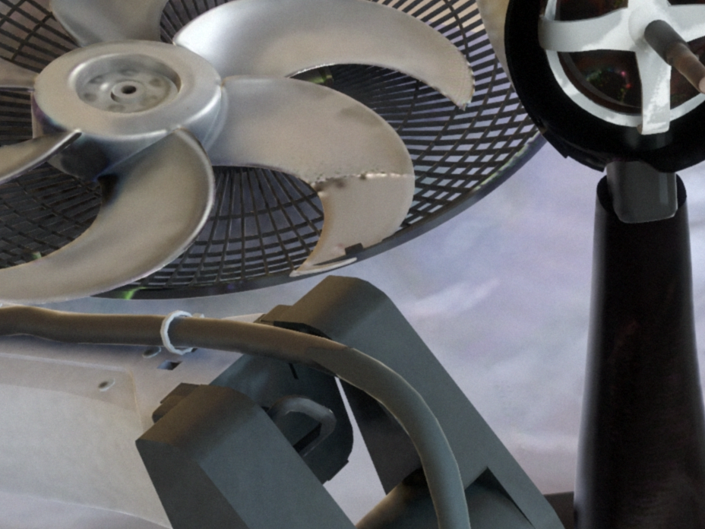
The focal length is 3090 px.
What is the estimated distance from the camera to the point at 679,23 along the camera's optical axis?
3.711 feet

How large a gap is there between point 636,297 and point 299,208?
1.589 feet

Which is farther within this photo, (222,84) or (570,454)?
(222,84)

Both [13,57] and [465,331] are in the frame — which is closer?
[465,331]

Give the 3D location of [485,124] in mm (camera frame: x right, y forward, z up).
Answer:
(76, 1751, 80)

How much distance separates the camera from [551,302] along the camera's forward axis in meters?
1.627

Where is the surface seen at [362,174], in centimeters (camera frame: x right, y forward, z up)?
(0.5, 163.0, 4.8)

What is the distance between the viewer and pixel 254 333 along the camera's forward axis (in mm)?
914

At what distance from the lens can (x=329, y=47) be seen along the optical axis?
1.743 m

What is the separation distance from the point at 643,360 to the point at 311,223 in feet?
1.470

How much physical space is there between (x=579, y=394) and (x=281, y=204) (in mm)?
215

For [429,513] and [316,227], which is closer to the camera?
[429,513]

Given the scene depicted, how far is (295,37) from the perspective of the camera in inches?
68.78

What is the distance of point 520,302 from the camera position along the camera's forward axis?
1.628m

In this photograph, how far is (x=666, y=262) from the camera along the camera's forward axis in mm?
1204

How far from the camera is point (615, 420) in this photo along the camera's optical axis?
49.01 inches

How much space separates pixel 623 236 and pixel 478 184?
427 millimetres
